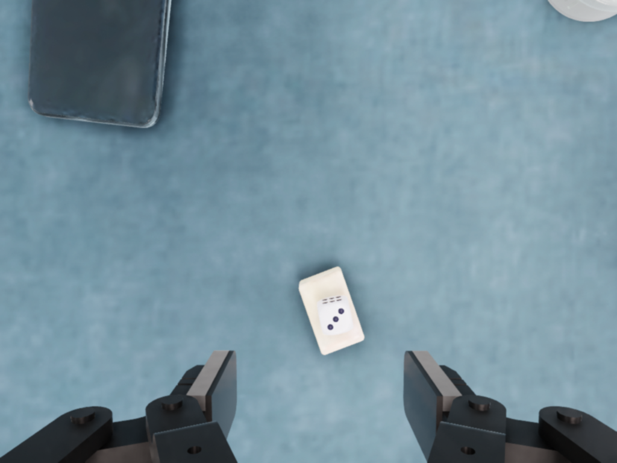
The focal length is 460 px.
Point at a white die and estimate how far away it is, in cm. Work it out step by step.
Pixel: (339, 313)
Edge pixels: (319, 318), (350, 312)
Size in the image = √((350 − 319)² + (318 − 312)²) = 32 px
Physical size ≈ 1.7 cm
Depth = focal length × physical size ÷ size in the image = 460 × 1.7 ÷ 32 = 24.4 cm
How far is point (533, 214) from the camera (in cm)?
26.5
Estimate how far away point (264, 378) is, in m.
0.277
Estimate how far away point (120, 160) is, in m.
0.266
